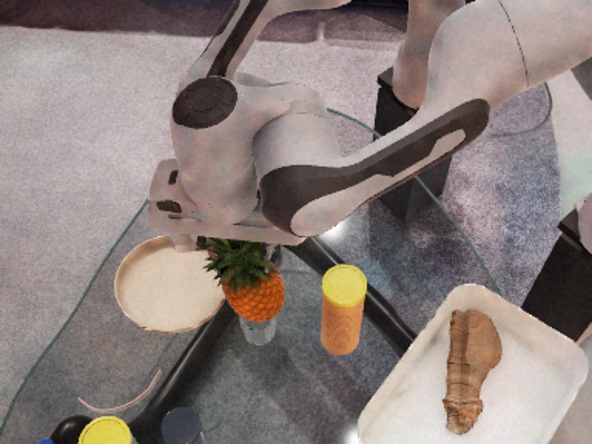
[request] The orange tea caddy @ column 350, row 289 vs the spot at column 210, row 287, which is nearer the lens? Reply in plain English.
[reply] Of the orange tea caddy @ column 350, row 289 and the spot at column 210, row 287, the lower depth value goes to the orange tea caddy @ column 350, row 289.
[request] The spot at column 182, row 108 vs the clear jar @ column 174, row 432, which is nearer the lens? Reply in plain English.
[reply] Of the spot at column 182, row 108 and the clear jar @ column 174, row 432, the lower depth value goes to the spot at column 182, row 108.
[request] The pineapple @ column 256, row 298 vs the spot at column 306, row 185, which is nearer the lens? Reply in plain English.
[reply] Of the pineapple @ column 256, row 298 and the spot at column 306, row 185, the lower depth value goes to the spot at column 306, row 185.
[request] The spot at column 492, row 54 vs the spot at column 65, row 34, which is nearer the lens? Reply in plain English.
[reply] Of the spot at column 492, row 54 and the spot at column 65, row 34, the lower depth value goes to the spot at column 492, row 54.
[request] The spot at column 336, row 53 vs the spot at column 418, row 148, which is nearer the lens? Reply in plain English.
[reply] Of the spot at column 336, row 53 and the spot at column 418, row 148, the lower depth value goes to the spot at column 418, row 148.
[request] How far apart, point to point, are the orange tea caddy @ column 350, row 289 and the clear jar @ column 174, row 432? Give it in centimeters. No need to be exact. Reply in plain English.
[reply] The direct distance between the orange tea caddy @ column 350, row 289 and the clear jar @ column 174, row 432 works out to 34cm.
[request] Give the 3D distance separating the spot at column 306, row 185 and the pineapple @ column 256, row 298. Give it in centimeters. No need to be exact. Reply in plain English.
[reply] Going straight from the spot at column 306, row 185 to the pineapple @ column 256, row 298 covers 37cm.
